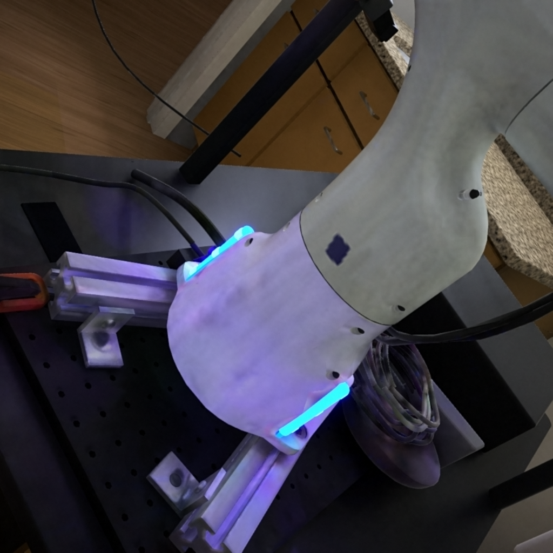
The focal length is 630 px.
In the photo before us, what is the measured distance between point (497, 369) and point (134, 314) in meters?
0.58

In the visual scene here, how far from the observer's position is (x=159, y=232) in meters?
0.70

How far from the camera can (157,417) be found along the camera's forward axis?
1.725ft

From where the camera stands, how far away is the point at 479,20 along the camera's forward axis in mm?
355

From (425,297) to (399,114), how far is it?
0.12 meters

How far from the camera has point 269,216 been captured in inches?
35.41

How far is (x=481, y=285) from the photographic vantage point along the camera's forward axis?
1078mm

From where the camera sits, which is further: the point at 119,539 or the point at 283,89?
the point at 283,89

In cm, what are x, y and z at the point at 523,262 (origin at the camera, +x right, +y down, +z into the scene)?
(51.7, -3.0, 133.1)

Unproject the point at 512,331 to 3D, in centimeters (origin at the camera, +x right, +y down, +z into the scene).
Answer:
(39.0, 9.1, 104.7)

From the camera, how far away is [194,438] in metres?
0.54

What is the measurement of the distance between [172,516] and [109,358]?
0.438ft

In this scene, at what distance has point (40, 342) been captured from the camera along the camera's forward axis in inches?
19.29

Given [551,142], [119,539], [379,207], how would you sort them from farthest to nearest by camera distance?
[119,539] → [379,207] → [551,142]

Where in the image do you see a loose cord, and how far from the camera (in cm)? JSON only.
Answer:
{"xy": [10, 170], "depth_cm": 54.3}

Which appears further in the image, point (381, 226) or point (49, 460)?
point (49, 460)

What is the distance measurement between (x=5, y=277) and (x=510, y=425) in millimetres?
710

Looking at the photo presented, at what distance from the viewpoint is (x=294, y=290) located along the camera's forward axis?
1.447 feet
